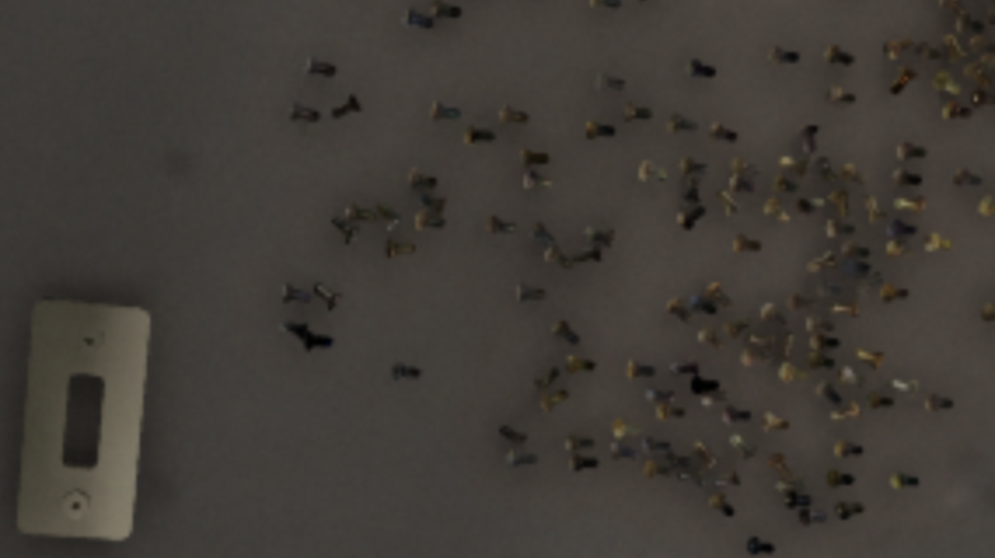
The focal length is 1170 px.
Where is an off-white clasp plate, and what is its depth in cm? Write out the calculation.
Position in the image: (54, 496)
Edge pixels: (74, 536), (92, 303)
Apparent size = sqrt((92 - 74)**2 + (536 - 303)**2) = 234 px
Real size ~ 4.7 cm
Distance from the camera = focal length * real size / apparent size = 1170 * 4.7 / 234 = 23.5 cm
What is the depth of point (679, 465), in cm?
24.9
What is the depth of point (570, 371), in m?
0.243
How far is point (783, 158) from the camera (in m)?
0.243
